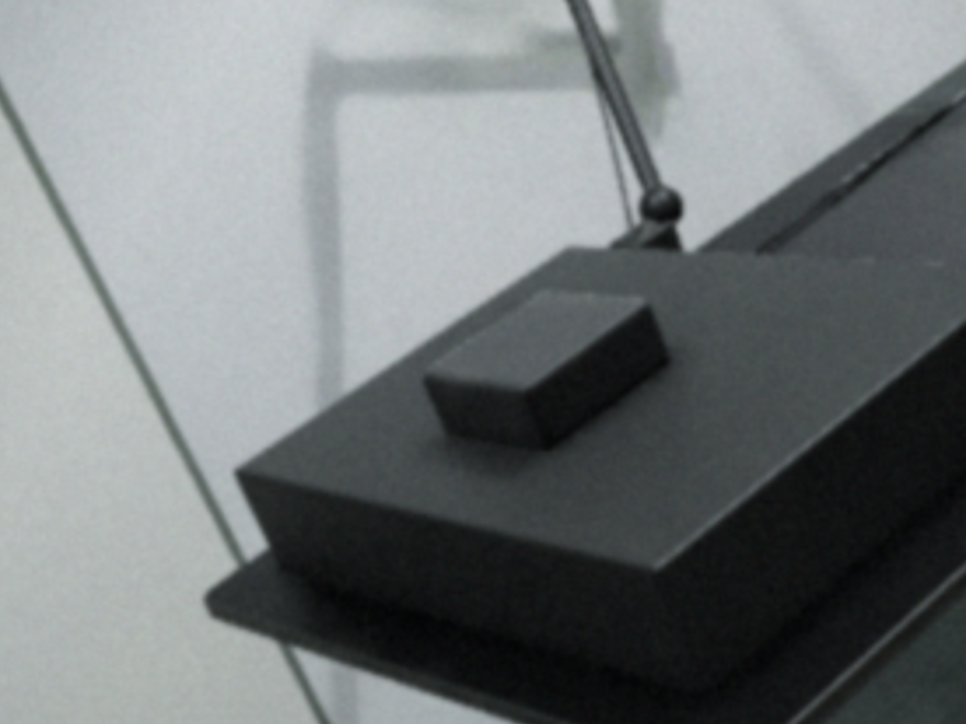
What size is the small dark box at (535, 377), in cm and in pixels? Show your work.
Physical size ≈ 16.1 cm
Edge pixels: (452, 433), (650, 301)
Size in the image = √((650 − 452)² + (433 − 301)²) = 238 px
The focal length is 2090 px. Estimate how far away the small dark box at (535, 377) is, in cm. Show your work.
Distance from the camera = focal length × physical size / size in the image = 2090 × 16.1 / 238 = 141.4 cm
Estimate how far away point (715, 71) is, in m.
2.530
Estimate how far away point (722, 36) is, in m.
2.524
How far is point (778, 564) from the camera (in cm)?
121.2
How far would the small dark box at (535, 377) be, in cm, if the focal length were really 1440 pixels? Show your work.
Distance from the camera = focal length × physical size / size in the image = 1440 × 16.1 / 238 = 97.4 cm
